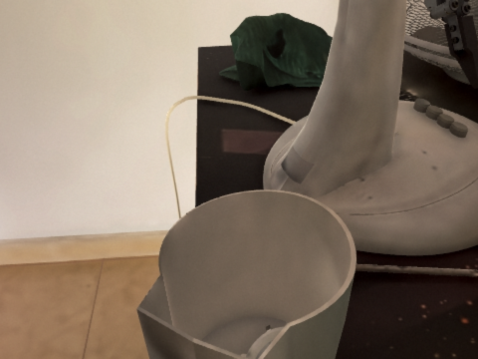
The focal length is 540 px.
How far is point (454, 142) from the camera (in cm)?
48.6
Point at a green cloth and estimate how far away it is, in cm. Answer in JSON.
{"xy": [306, 47], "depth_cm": 67.9}
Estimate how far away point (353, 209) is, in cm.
43.2
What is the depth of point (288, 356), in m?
0.249
